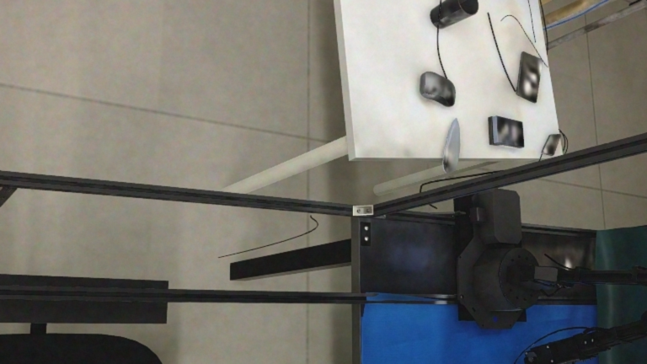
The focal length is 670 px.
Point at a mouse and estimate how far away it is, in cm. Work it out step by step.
Location: (444, 96)
Edges: (433, 100), (443, 76)
Apparent span = sqrt((443 - 433)^2 + (100 - 76)^2) = 26 px
True span: about 5.6 cm
Distance = focal length * true span / apparent span = 670 * 5.6 / 26 = 144.3 cm
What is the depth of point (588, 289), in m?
1.641
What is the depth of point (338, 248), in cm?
147.5
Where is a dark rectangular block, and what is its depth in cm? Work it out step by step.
Location: (511, 128)
Edges: (505, 117), (505, 147)
Apparent span = 147 - 117 = 30 px
True span: about 6.9 cm
Distance = focal length * true span / apparent span = 670 * 6.9 / 30 = 154.1 cm
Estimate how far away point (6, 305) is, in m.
0.986
